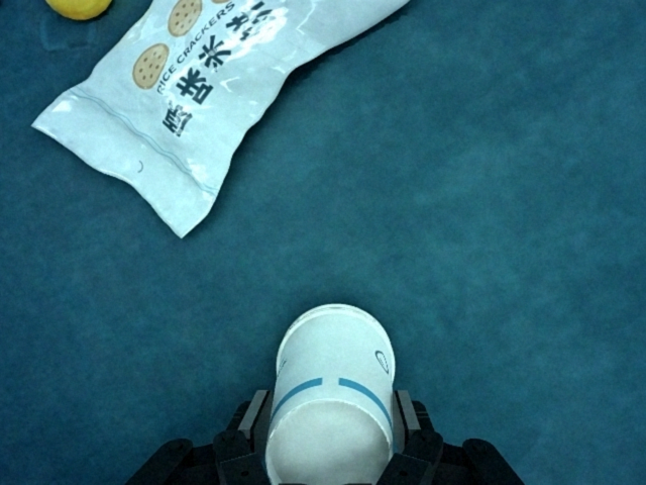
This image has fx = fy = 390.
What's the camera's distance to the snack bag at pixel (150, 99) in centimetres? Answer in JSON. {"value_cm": 23.9}
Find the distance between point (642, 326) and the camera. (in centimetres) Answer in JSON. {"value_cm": 25.5}
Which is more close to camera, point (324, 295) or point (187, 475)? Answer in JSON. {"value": "point (187, 475)"}
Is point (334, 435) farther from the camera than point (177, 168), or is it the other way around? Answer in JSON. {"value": "point (177, 168)"}
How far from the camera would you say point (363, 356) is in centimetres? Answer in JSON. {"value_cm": 19.6}
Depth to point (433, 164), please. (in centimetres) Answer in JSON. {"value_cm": 25.5}
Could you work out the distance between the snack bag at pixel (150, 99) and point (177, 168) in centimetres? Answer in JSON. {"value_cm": 4.2}
